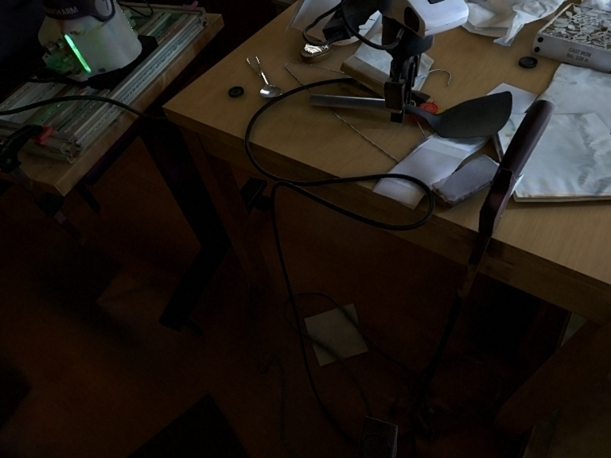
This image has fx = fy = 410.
I want to know how far the white paper at x=431, y=161 is from the camera.
624 millimeters

Please give distance of the openwork rectangular holder at x=575, y=46 from the black spatula at x=470, y=114.
262 millimeters

How long would a straight line from the flat square sheet at x=330, y=323 to the white paper at x=431, y=161 be?
793 millimeters

Measure how far the surface at x=348, y=319 and the surface at x=362, y=47 are from each other.
800 millimeters

What's the z-distance of the openwork rectangular holder at x=575, y=46 from the camera?
724 millimeters

Please identify which of the black spatula at x=470, y=114 and the flat square sheet at x=330, y=323 is nearest the camera.
The black spatula

